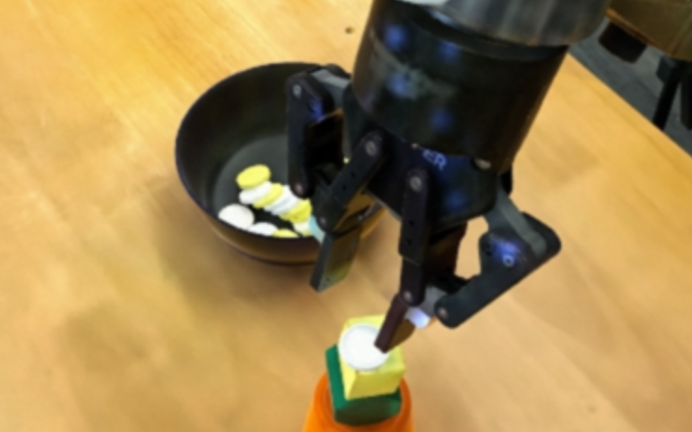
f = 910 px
> Depth to the yellow block at <352, 389>, please. (in centimetres)
About 48.1 cm
> Which is the more distant of the spot at <427, 83> and the green block at <384, 408>?
The green block at <384, 408>
> Can you tell how far the spot at <25, 216> is from the camera? (in centimetres)
About 70.6 cm
> what depth is the spot at <260, 285> at
(in centimetres)
About 67.5 cm
